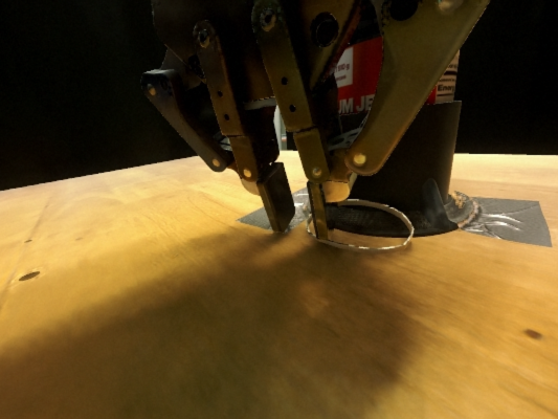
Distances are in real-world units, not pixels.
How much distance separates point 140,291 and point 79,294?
0.032 m

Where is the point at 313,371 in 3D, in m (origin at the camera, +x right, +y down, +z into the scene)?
(0.009, 0.045, 0.069)

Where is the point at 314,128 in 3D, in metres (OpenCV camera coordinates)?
(0.013, -0.030, 0.090)

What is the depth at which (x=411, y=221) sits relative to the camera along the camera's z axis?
0.139m

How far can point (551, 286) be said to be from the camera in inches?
3.64

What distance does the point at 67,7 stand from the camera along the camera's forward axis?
1.627ft

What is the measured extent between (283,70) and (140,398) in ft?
0.348

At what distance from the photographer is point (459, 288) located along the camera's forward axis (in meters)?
0.095

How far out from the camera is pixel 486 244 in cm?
12.2

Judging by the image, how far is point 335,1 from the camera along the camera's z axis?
0.226 feet

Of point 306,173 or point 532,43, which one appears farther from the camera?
point 532,43

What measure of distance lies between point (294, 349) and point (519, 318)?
0.072m

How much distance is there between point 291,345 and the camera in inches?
3.03

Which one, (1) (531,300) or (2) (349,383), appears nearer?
(2) (349,383)

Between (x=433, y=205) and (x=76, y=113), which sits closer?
(x=433, y=205)

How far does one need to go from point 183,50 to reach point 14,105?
2.145 feet

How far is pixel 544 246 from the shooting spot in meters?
0.116
